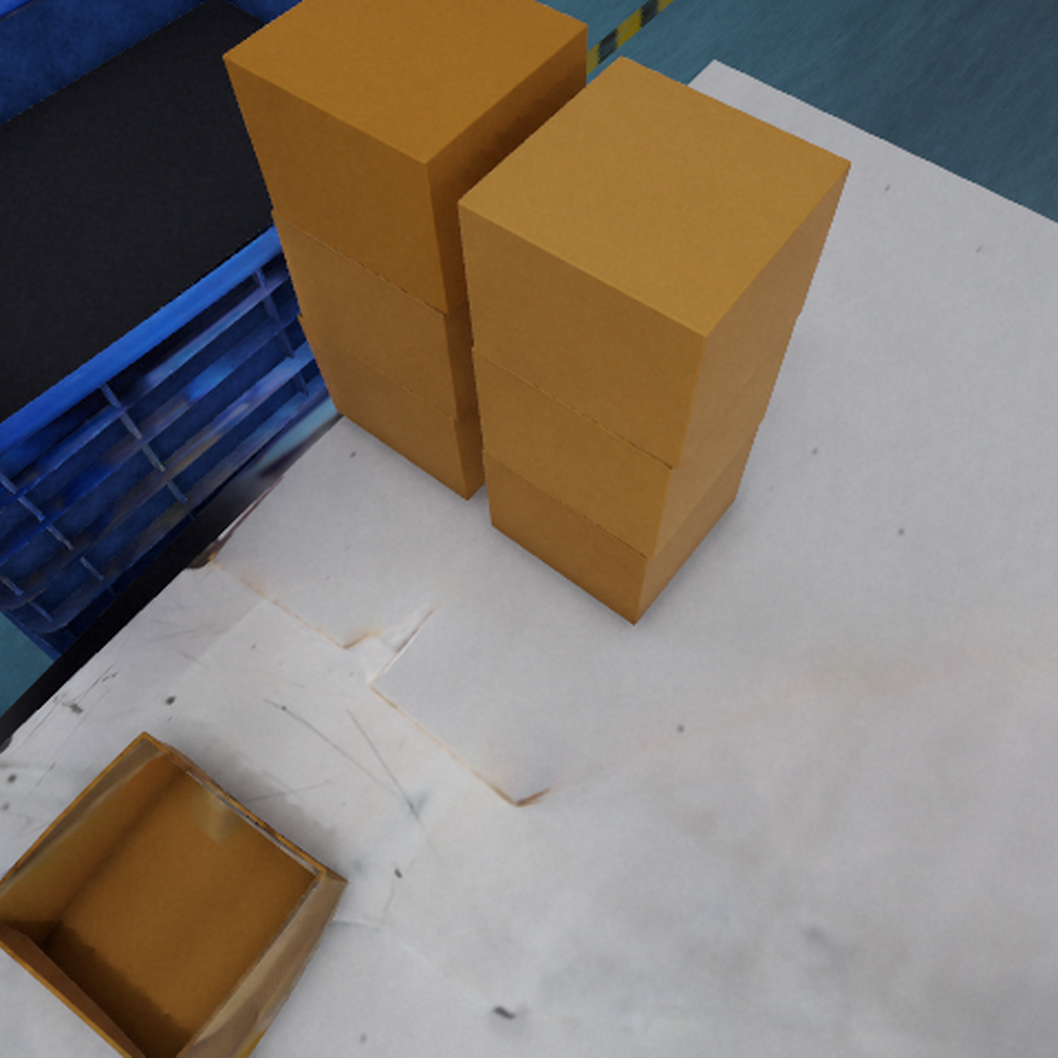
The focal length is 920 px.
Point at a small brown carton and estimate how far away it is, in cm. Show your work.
Position in the image: (128, 948)
Endpoints: (48, 824), (284, 1006)
Apparent size = sqrt((284 - 48)**2 + (1006 - 824)**2) = 298 px
Real size ~ 16.2 cm
Distance = focal length * real size / apparent size = 920 * 16.2 / 298 = 50.0 cm
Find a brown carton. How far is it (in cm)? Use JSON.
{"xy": [534, 450], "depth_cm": 53.3}
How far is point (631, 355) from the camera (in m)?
0.41
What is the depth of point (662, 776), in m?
0.58
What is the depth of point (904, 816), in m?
0.57
